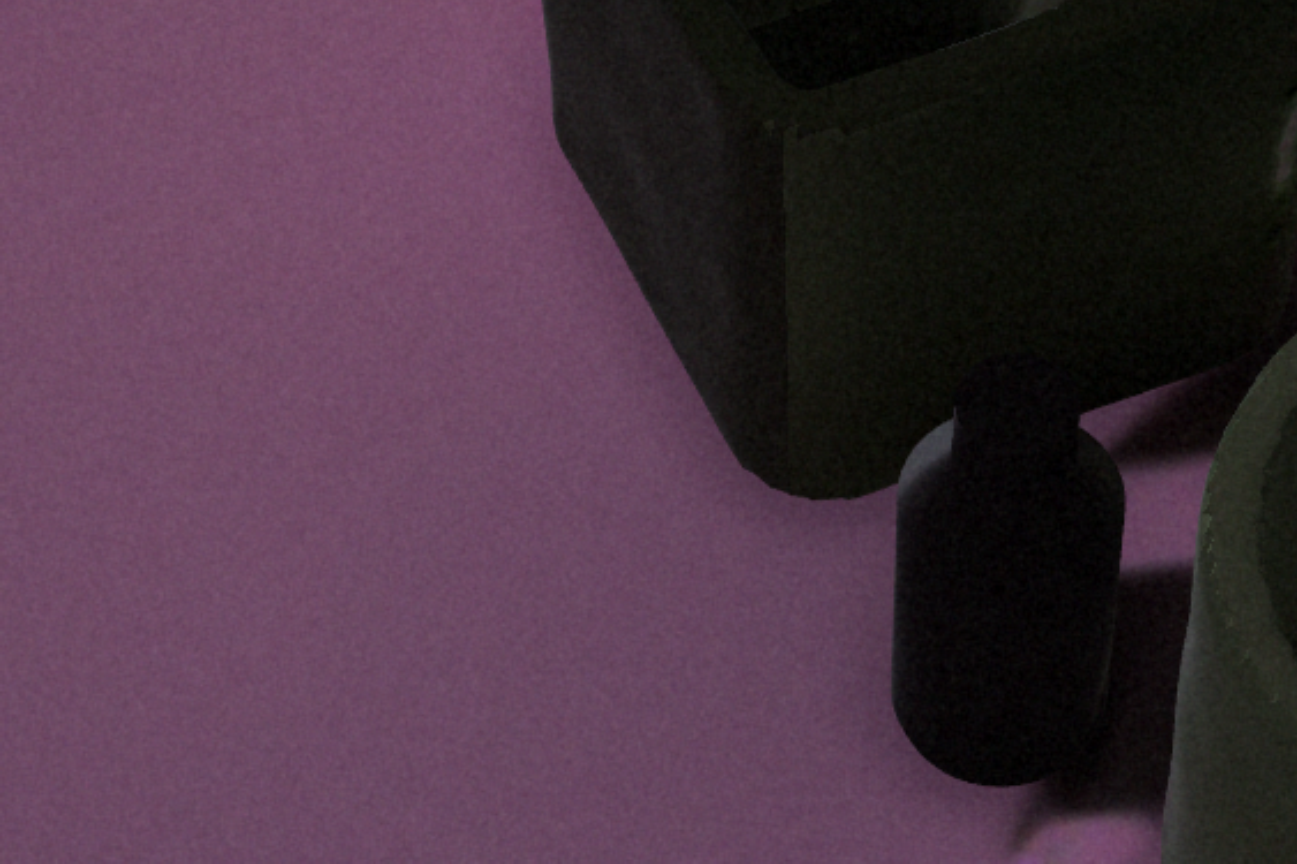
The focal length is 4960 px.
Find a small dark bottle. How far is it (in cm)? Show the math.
Pixel: (1017, 662)
Opposite edges: (894, 566), (1119, 574)
Size in the image = sqrt((1119 - 894)**2 + (574 - 566)**2) = 225 px
True size ~ 2.6 cm
Depth = focal length * true size / size in the image = 4960 * 2.6 / 225 = 57.3 cm
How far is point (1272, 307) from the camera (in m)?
0.623
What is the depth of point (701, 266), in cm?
59.7
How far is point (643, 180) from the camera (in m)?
0.609
